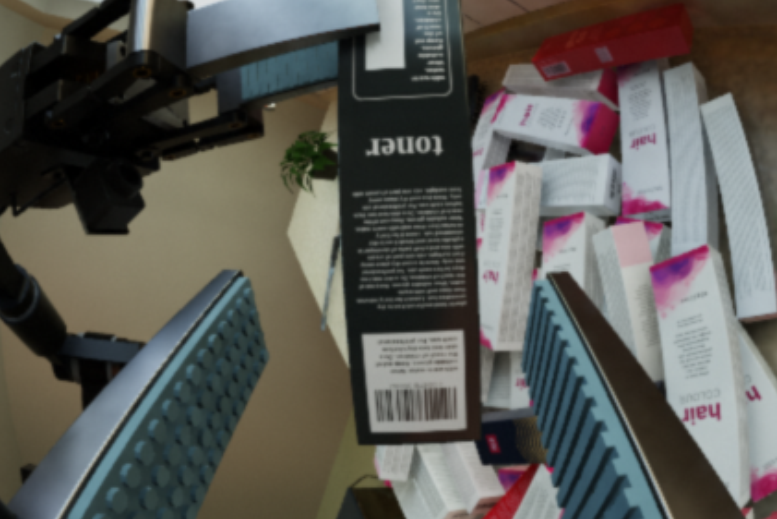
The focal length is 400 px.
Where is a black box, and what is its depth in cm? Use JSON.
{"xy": [429, 244], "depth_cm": 11.6}
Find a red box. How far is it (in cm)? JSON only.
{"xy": [639, 30], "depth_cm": 27.4}
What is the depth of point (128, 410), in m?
0.039
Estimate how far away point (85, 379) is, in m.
0.396
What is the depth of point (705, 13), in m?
0.261
